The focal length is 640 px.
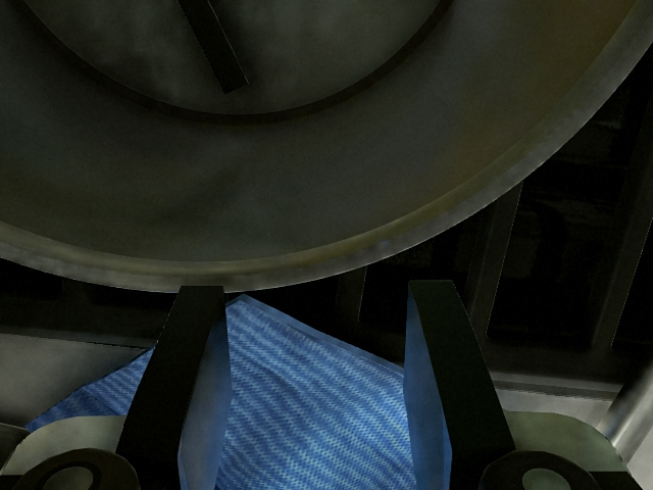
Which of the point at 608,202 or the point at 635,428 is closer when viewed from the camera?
the point at 635,428

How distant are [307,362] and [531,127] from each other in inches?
5.51

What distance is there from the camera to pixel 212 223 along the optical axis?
0.490 feet

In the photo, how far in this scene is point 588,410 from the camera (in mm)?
302

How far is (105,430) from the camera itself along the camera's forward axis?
0.244 feet

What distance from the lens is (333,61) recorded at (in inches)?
8.06

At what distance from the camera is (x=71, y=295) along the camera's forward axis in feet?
0.77

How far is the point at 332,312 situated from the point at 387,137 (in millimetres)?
101

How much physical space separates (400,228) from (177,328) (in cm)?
5.5

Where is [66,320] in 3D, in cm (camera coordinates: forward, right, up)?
(23.9, -9.6, -2.8)

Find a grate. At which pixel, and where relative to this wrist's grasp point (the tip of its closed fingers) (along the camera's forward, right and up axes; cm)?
(649, 166), offset (12.2, 11.6, 4.3)

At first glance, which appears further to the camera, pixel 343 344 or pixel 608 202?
pixel 608 202

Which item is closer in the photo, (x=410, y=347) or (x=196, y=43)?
(x=410, y=347)

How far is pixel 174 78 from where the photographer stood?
0.673 ft

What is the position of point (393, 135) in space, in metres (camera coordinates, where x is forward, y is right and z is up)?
(0.167, 0.017, 0.028)

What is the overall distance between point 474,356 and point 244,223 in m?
0.08

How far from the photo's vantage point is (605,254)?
0.815 feet

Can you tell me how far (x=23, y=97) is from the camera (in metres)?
0.17
